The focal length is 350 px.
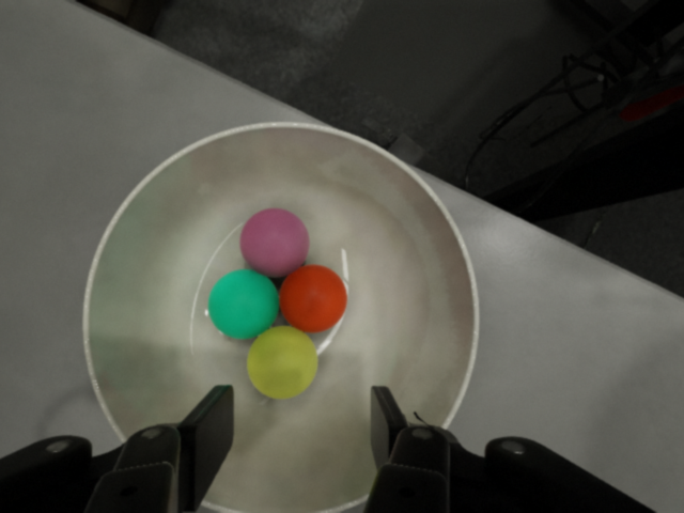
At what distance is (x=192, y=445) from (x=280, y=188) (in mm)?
143

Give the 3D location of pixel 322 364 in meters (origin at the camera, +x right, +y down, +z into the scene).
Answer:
(-0.013, 0.068, 0.216)

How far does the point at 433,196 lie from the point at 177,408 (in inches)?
6.57

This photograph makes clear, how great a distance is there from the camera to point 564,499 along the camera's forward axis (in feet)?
0.206

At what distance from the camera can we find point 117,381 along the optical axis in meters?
0.157

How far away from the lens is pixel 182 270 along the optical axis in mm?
197

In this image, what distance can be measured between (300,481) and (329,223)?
0.138 metres

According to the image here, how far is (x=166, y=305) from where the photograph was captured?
19.2 centimetres

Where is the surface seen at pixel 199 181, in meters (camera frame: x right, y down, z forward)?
(-0.073, -0.039, 0.173)

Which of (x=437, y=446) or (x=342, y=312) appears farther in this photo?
(x=342, y=312)

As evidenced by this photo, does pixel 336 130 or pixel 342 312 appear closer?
pixel 336 130

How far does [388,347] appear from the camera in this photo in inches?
8.15

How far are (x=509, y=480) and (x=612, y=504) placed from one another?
17 millimetres

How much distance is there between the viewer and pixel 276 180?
0.641ft

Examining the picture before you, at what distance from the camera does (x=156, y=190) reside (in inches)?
6.27

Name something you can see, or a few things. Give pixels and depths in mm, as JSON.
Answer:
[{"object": "green ball", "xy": [231, 297], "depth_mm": 179}, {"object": "yellow ball", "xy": [290, 375], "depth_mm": 178}, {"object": "pink ball", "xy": [271, 234], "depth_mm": 178}, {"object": "red ball", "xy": [306, 296], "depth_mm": 183}]

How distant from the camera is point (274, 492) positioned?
160 mm

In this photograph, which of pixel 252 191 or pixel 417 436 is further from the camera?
pixel 252 191
